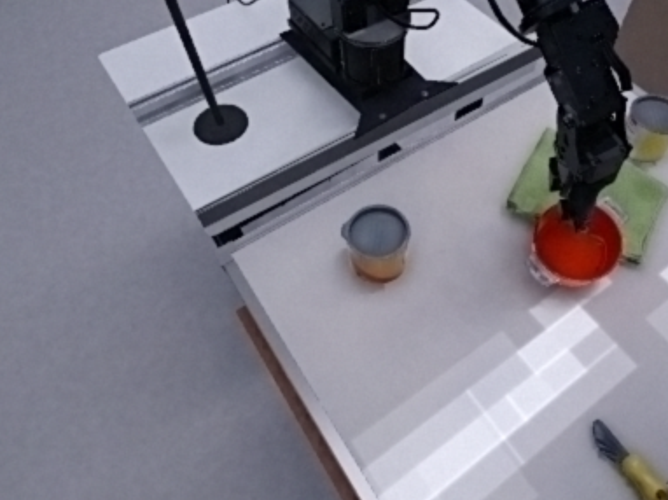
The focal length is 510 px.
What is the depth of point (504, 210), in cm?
61.1
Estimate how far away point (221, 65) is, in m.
0.740
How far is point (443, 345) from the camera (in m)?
0.520
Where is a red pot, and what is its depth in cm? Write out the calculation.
Pixel: (556, 256)
Edge pixels: (531, 249), (622, 237)
Apparent size = √((622 - 531)² + (249 - 237)²) = 92 px
Real size ≈ 9.3 cm
Depth = focal length · real size / apparent size = 510 · 9.3 / 92 = 51.6 cm
